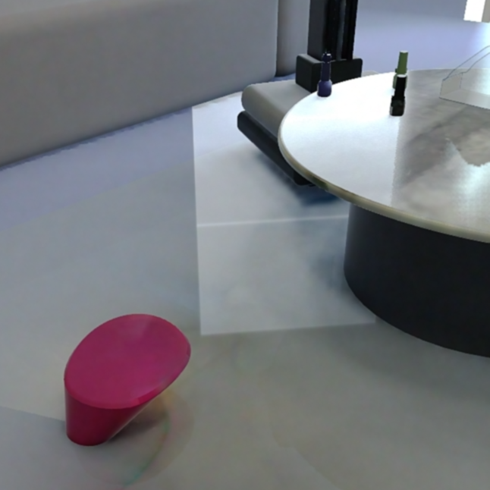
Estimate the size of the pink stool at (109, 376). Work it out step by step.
True size ≈ 24.4 cm
Edge pixels: (65, 417), (170, 322)
Apparent size = √((170 − 65)² + (417 − 322)²) = 142 px
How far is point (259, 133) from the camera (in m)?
1.90
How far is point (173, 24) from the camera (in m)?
2.21
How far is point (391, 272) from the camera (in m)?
1.22
